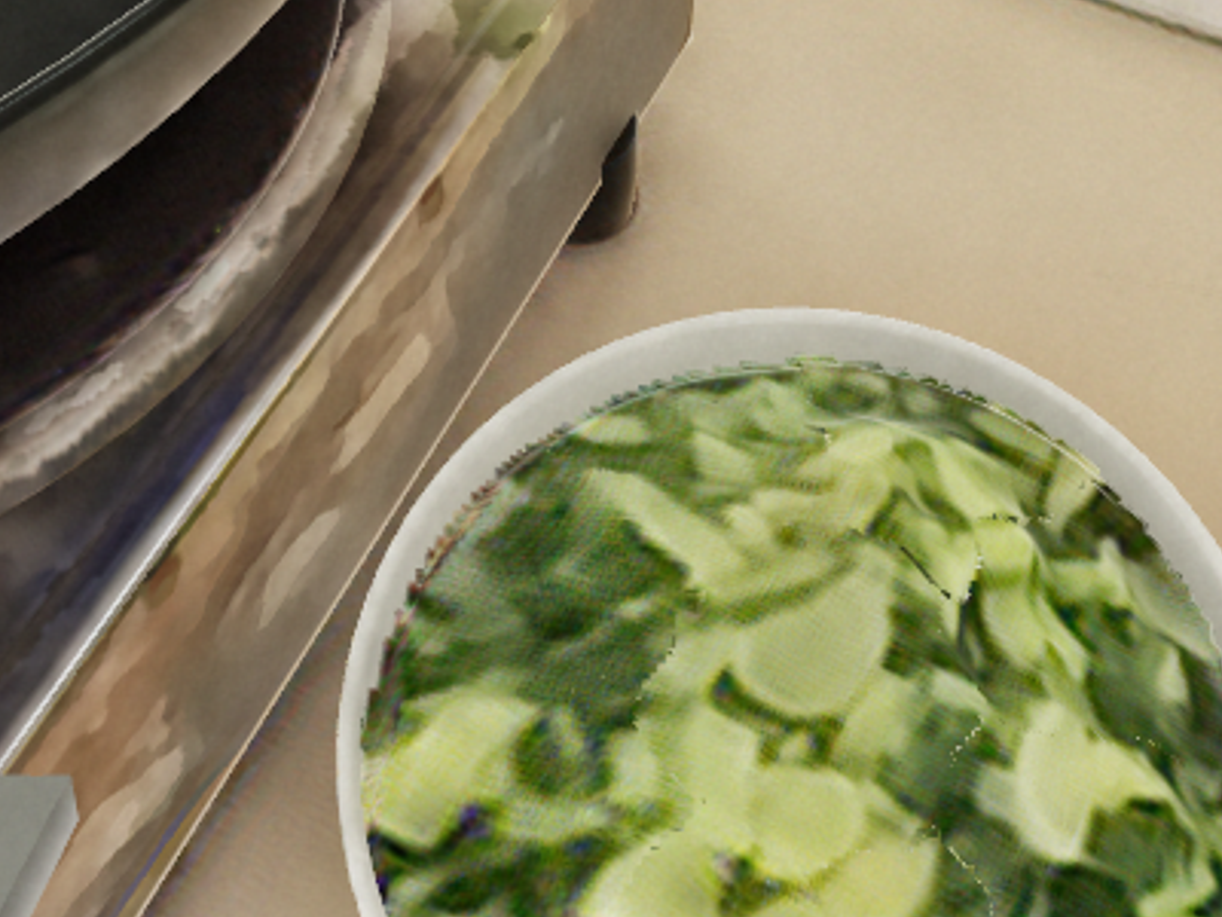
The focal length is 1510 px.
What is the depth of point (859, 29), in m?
0.442
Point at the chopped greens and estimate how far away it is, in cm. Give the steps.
Location: (859, 655)
Edges: (755, 833), (885, 541)
Apparent size = sqrt((885 - 755)^2 + (833 - 541)^2) = 320 px
True size: about 4.9 cm
Distance from the camera = focal length * true size / apparent size = 1510 * 4.9 / 320 = 23.1 cm
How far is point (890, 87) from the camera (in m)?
0.428
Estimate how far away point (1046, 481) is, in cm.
27.1
